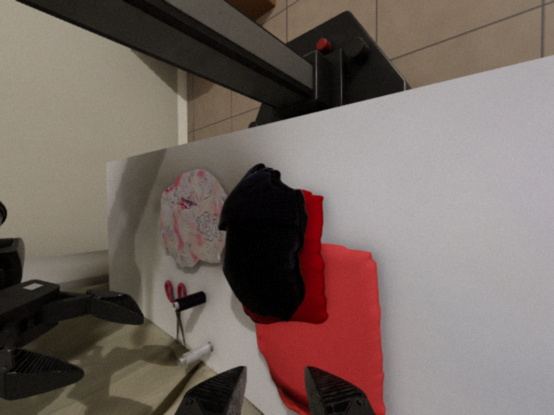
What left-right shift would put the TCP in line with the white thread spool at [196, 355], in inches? About 5.5 in to the left, I think.
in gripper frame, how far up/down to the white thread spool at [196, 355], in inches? The TCP, moving up or down in the gripper's own frame to center on the white thread spool at [196, 355], needs to go 4.5 in down.
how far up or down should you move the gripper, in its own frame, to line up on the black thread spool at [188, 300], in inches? For the arm to point straight at the black thread spool at [188, 300], its up/down shift in the gripper's frame is 0.9 in down.
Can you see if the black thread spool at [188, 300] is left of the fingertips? Yep.
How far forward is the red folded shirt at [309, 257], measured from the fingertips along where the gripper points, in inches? I'd say 3.3 in.
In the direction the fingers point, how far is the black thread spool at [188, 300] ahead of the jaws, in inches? The black thread spool at [188, 300] is 10.4 in ahead.
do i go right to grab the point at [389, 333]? Yep.
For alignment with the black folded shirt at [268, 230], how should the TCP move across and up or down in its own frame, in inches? The alignment correction needed for the black folded shirt at [268, 230] in the tool frame is 0.3 in to the left and 4.0 in up.
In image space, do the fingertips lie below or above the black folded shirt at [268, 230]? The fingertips appear below the black folded shirt at [268, 230] in the image.
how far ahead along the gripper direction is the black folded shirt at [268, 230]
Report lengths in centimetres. 9.1 cm in the pointing direction.
